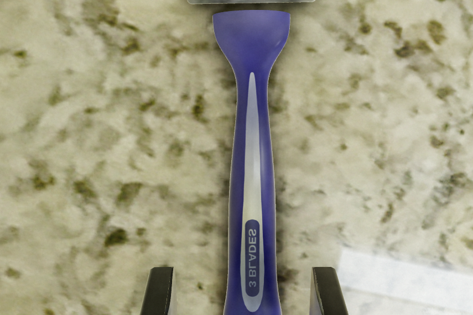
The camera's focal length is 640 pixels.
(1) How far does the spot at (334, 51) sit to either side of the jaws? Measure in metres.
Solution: 0.028 to the right
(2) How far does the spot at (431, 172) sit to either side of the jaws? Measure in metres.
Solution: 0.060 to the right
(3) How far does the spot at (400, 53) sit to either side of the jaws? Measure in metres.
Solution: 0.049 to the right
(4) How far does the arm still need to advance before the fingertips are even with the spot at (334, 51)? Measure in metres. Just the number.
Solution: 0.031
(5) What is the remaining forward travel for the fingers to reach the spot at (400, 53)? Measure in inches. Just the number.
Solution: 1.2
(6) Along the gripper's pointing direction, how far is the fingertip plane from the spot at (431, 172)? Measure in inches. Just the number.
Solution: 0.9
